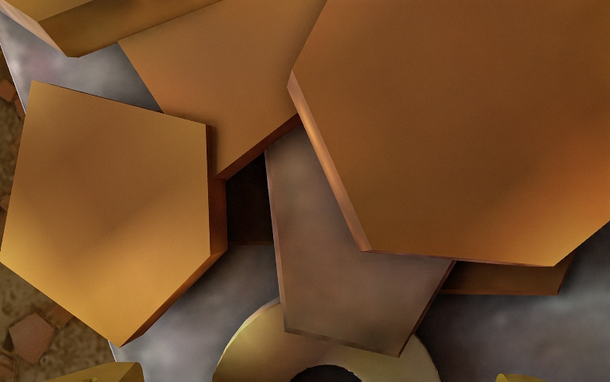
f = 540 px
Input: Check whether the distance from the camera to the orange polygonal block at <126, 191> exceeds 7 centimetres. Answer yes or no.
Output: Yes
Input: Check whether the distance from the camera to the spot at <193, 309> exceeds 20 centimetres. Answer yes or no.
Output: No
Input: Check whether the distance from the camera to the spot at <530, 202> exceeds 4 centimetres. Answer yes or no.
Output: Yes
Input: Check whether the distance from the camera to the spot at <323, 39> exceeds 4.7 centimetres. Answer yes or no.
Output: Yes
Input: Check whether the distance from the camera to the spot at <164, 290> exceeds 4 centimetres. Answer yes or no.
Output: Yes
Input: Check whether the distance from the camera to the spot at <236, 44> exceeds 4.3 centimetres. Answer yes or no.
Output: Yes
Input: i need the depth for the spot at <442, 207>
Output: 8.5 centimetres
